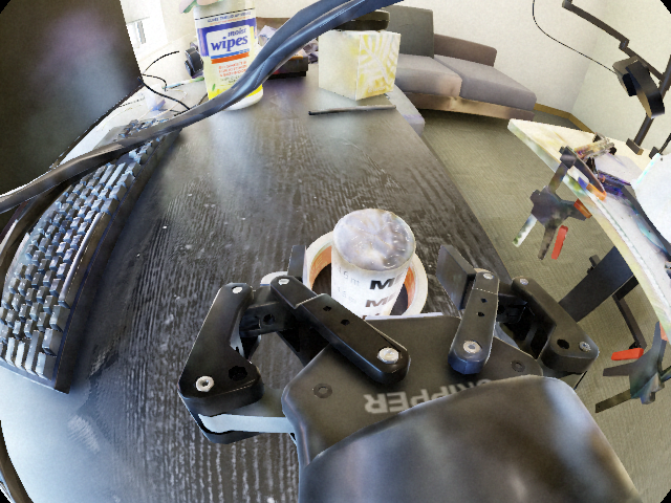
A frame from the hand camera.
<question>Tell me the distance from the viewpoint to the dark thin stick near <359, 109>.</question>
<answer>44.1 centimeters.</answer>
<question>Which is nearer to us in this shot, the point at <548, 159> or the point at <429, 412>?</question>
<answer>The point at <429, 412>.</answer>
<question>I want to know how far the yellow patterned tissue box near <348, 53> is from the camera.</question>
<answer>41.7 centimeters.</answer>
<question>What's the depth to the point at <239, 389>?</question>
<answer>6.5 centimeters.</answer>
